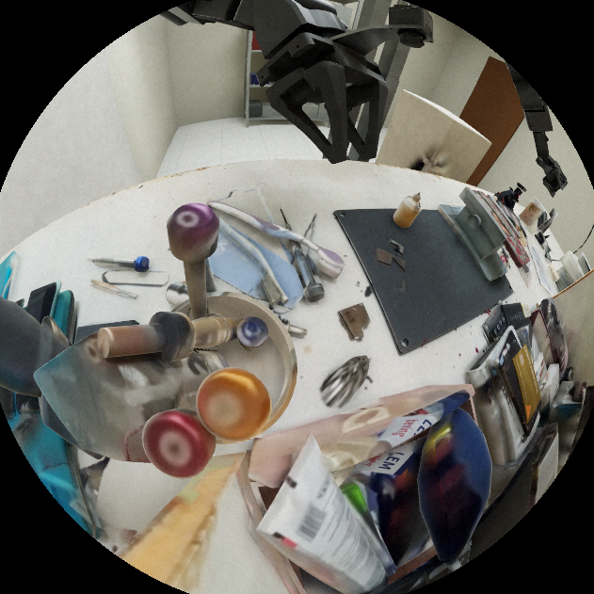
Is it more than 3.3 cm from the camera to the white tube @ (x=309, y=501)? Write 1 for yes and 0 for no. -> 1
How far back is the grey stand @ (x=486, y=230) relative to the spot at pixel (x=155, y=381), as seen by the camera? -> About 16.6 cm.
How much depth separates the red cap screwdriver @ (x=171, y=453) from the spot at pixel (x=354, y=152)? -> The spot at pixel (x=354, y=152) is 58.6 cm farther back.
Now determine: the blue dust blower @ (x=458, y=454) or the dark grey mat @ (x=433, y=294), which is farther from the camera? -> The dark grey mat sits farther back.
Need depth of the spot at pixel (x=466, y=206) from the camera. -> Estimated at 26.4 cm.
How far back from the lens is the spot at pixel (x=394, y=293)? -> It's about 22.0 cm away.
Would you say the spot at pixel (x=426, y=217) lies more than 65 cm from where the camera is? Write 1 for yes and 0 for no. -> 0
